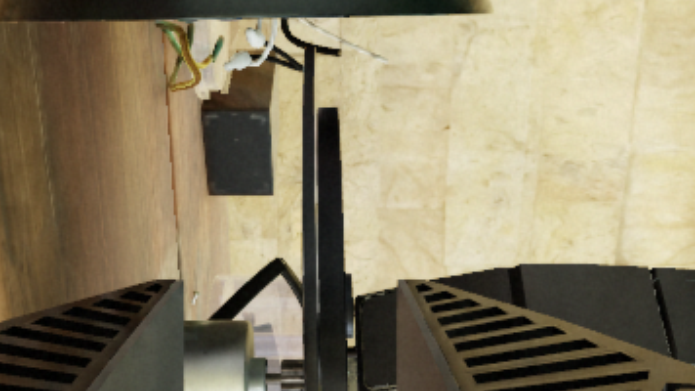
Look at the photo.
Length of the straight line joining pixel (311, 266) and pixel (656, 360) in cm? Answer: 5.2 cm
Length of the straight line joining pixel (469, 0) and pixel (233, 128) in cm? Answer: 39.2 cm
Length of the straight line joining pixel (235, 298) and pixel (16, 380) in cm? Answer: 21.4 cm
